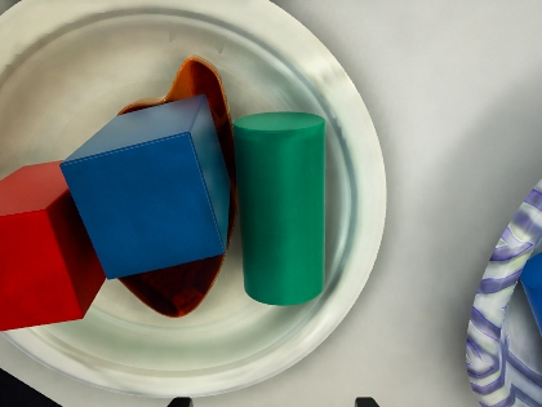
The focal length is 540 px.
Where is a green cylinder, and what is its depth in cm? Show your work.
Pixel: (274, 264)
Edges: (278, 111), (278, 306)
Apparent span = 306 − 111 = 195 px
True span ≈ 6.4 cm
Depth = focal length × true span / apparent span = 540 × 6.4 / 195 = 17.7 cm
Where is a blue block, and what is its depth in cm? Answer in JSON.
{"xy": [164, 153], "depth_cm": 12.0}
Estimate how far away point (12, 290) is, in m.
0.131
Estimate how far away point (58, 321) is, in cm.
13.6
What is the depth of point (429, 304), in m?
0.231
